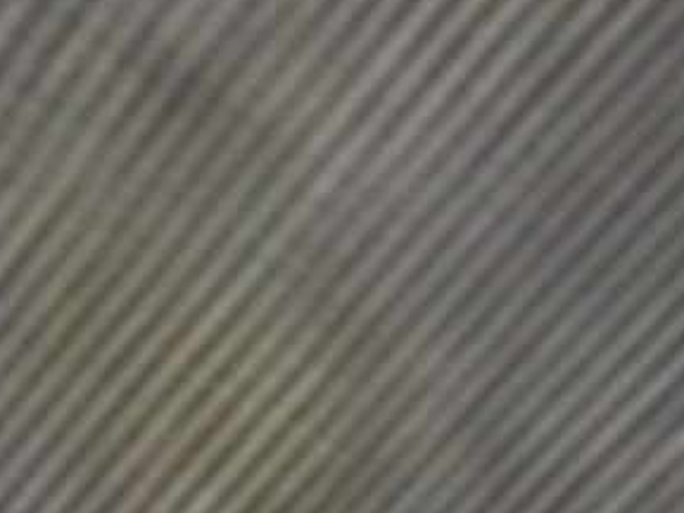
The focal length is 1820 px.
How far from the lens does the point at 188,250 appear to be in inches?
7.01

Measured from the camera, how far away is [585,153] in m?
0.18

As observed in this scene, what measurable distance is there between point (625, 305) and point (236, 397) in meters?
0.04

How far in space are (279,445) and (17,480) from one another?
2.8 cm

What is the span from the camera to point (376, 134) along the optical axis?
0.570 feet

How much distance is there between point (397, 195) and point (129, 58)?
2.9cm

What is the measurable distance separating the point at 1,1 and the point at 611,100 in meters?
0.06

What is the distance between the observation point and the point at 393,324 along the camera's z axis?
0.18 meters

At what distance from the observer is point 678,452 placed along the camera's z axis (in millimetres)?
193

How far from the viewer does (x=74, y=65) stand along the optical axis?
6.62 inches

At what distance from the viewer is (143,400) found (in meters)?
0.19

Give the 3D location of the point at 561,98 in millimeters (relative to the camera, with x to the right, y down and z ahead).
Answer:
(21, -15, 173)

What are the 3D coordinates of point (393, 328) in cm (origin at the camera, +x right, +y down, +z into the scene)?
(0.5, 0.7, 18.4)

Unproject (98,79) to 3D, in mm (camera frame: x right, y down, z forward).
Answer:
(-23, -16, 169)

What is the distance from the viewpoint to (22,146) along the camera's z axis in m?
0.17

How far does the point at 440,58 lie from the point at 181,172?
0.088 feet

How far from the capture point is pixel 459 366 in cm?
18.7
